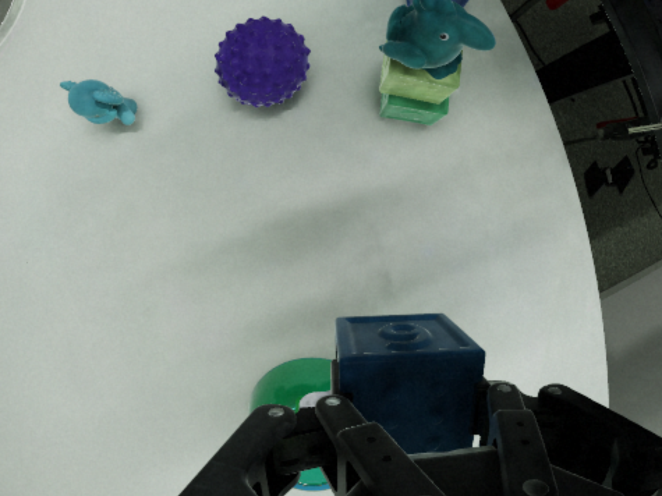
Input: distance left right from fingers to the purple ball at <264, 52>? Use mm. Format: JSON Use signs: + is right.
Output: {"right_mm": -79}
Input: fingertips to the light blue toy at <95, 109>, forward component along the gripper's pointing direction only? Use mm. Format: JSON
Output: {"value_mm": 147}
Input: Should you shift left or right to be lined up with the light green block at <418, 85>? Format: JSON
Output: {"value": "right"}
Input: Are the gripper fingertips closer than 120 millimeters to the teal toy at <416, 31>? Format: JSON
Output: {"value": false}
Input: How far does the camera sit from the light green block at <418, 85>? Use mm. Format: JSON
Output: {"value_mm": 254}
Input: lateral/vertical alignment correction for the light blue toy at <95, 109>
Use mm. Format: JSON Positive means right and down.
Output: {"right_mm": -236, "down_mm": -176}
